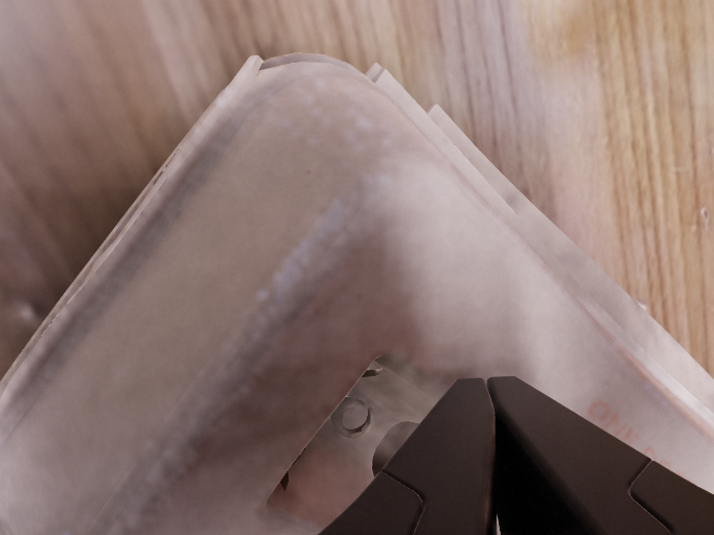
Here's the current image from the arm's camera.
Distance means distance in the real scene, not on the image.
1. How far apart, point to point, are point (81, 210) and point (302, 376)? Tell me briefly.
distance from point (81, 210) to point (302, 376) is roughly 7.1 cm
2. depth from camera for point (94, 353)
Use a full sentence.
The distance between the camera and point (94, 353) comes out to 12.1 cm.
3. How far is point (94, 353) away from point (245, 259)? Use a full sentence.
The direct distance between point (94, 353) and point (245, 259) works out to 3.1 cm.
